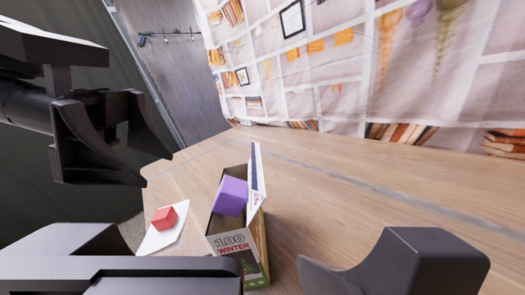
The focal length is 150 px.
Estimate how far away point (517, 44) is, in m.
0.301
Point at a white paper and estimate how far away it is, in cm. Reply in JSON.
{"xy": [156, 241], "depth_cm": 37.5}
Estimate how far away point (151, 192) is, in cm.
58.1
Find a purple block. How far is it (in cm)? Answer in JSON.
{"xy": [226, 193], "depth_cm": 20.7}
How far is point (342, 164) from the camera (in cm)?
48.0
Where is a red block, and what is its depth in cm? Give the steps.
Location: (162, 216)
Endpoints: (161, 208), (167, 229)
Apparent span = √((167 - 161)² + (229 - 208)²) = 22 px
Real span ≈ 5.8 cm
Distance from the camera = focal length × real span / apparent span = 150 × 5.8 / 22 = 39.5 cm
